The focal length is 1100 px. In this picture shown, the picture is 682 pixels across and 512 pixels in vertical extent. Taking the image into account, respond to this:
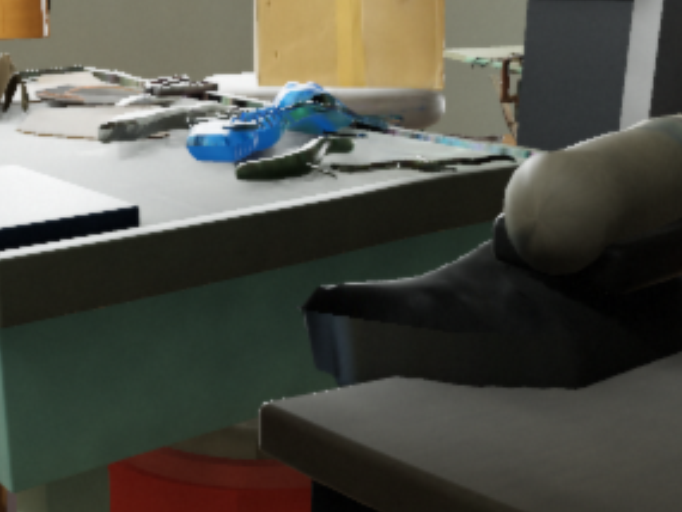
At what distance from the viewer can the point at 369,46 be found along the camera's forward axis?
186.0 centimetres

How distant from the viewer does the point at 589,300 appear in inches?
25.68

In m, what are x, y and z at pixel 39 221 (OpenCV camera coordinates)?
(-0.175, -0.020, 0.635)

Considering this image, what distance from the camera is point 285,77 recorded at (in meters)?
1.855

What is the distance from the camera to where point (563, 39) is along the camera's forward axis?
148.8 cm

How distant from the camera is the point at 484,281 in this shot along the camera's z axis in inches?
25.90

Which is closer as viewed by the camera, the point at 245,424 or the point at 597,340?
the point at 597,340

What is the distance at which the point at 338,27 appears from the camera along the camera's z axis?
1.846 meters

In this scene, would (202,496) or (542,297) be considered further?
(202,496)

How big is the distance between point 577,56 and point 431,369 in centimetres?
97.0

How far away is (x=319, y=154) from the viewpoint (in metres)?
0.844

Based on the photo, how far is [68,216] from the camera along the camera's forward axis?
646 millimetres

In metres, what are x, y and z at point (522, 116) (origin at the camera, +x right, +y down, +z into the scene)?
(0.247, -0.189, 1.536)

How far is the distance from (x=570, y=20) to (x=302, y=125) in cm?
60.4

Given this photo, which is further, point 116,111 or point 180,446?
point 116,111

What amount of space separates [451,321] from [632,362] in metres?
0.109

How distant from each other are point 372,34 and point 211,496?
1120mm
